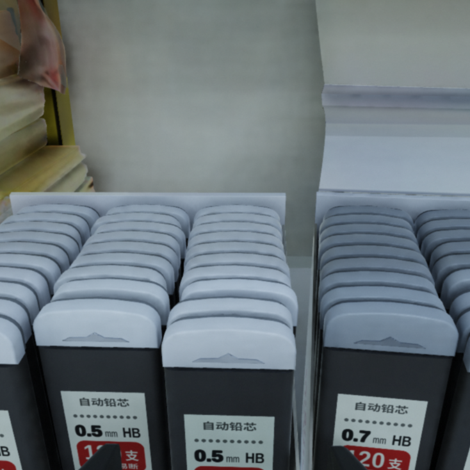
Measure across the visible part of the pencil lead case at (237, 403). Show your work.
Real span: about 3.2 cm
Edges: (167, 403), (292, 403)
Span in the image = 292 - 167 = 125 px
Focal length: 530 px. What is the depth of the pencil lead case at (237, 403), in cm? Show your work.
Depth = focal length * real span / span in the image = 530 * 3.2 / 125 = 13.6 cm
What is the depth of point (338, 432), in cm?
15.1
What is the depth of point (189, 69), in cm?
36.9
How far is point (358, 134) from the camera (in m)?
0.228
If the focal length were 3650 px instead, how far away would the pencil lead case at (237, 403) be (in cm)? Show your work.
Depth = focal length * real span / span in the image = 3650 * 3.2 / 125 = 93.4 cm
